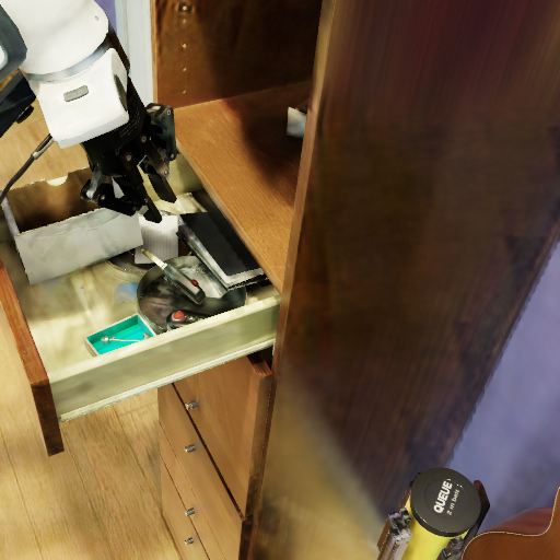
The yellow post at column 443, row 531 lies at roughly sixty-seven centimetres from the camera.
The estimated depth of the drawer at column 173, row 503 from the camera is one hundred fifty-seven centimetres.
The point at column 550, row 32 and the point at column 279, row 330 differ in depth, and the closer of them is the point at column 550, row 32.
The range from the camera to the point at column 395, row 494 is one hundred thirty-one centimetres.
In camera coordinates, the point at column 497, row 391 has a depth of one hundred fifteen centimetres.
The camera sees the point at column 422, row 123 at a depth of sixty-six centimetres.
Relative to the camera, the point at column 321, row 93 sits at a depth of fifty-eight centimetres.
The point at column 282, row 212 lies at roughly eighty-three centimetres from the camera.
